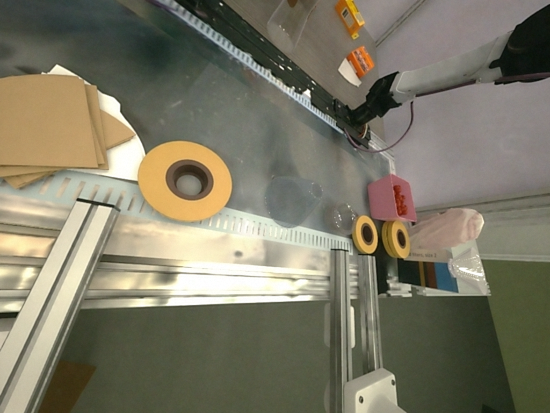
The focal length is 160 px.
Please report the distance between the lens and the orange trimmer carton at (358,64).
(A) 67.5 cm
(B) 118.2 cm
A
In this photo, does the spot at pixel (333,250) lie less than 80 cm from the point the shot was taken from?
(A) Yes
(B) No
A
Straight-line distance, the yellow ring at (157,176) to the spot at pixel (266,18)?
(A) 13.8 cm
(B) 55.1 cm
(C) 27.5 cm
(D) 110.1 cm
B
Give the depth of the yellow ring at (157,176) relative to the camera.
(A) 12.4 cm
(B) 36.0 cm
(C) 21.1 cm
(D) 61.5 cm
C
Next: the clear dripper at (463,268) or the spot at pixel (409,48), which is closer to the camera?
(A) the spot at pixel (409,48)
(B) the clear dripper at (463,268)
B
